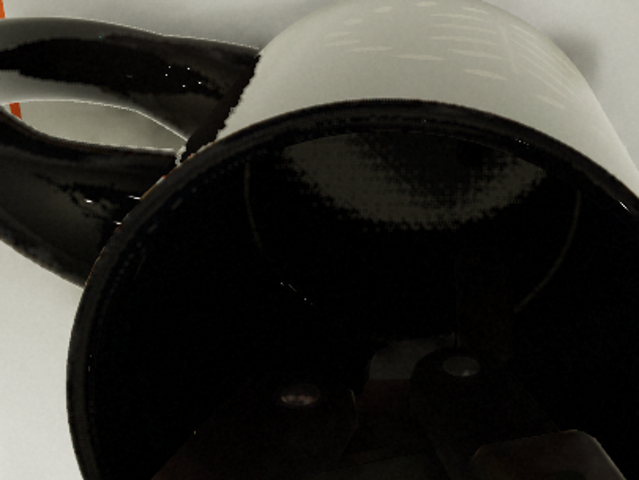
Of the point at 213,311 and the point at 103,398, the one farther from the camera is the point at 213,311.
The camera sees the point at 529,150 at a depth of 12 cm.
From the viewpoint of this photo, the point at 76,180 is 14 cm away.
